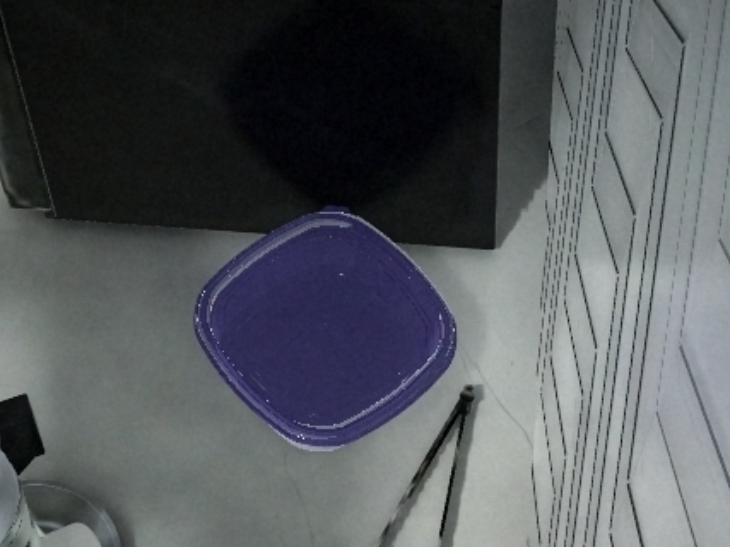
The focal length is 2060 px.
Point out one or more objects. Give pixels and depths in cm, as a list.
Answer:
- purple lidded container [318,223]: 161.1 cm
- purple lid [349,288]: 158.6 cm

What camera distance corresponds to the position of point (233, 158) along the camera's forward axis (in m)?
1.57

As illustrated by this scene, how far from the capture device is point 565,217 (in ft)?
4.92

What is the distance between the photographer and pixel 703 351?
0.79 meters

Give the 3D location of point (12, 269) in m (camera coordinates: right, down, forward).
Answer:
(-0.283, -0.003, 1.656)

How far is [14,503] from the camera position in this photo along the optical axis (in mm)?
986

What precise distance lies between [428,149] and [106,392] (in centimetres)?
31.5

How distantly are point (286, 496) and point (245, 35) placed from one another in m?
0.36

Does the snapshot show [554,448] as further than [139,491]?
No

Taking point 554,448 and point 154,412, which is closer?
point 554,448

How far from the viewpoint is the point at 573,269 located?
1.39 m

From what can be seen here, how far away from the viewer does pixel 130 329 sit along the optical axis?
1.63 meters

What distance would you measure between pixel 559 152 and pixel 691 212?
2.494ft

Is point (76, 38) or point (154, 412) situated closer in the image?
point (76, 38)

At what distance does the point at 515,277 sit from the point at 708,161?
2.791 feet

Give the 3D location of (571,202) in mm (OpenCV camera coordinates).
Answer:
(145, -50, 1453)

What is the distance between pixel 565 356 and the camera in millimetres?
1390

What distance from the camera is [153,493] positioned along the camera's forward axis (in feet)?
5.13
